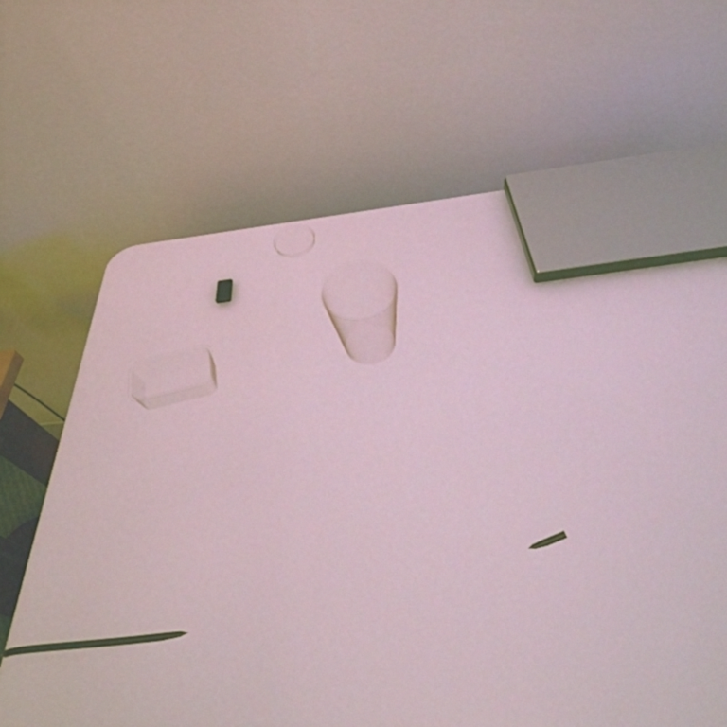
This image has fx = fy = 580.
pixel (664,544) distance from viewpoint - 49 cm.
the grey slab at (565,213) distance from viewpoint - 69 cm.
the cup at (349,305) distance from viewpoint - 63 cm.
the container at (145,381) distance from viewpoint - 66 cm.
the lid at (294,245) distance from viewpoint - 75 cm.
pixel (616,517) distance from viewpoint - 50 cm.
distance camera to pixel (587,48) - 73 cm.
